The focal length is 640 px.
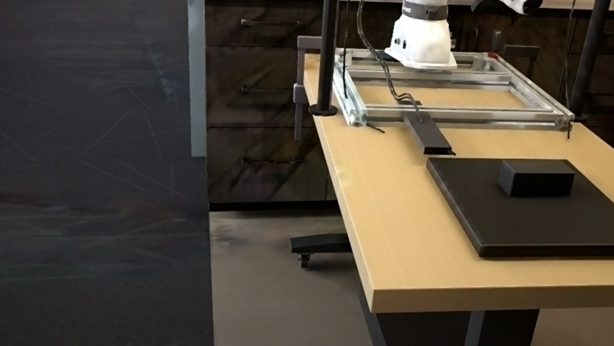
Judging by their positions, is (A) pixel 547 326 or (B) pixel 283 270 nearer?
(A) pixel 547 326

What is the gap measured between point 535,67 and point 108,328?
167.7cm

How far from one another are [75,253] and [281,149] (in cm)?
77.1

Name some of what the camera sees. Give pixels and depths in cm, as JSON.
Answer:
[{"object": "black flat slab", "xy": [573, 231], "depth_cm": 97.0}, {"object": "drawer", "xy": [242, 21], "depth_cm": 204.3}]

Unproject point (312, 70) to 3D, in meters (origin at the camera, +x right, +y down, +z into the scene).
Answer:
(0.015, -0.274, 1.725)

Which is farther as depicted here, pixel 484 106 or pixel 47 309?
pixel 47 309

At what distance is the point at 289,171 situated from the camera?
2.33 metres

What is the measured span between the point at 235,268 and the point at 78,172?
964 mm

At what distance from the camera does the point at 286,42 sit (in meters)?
2.13

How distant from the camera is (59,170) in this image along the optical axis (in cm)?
270.7

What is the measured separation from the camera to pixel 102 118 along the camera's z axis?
3.26 meters

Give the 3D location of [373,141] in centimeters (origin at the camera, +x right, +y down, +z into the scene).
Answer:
(13.6, -6.4, 130.6)

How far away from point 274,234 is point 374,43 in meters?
0.76

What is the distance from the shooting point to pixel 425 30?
1.62 meters

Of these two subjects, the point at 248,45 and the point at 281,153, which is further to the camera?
the point at 281,153

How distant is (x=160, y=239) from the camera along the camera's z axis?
2.27m

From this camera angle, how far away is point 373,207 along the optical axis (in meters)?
1.05

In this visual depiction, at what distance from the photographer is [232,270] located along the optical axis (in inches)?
83.35
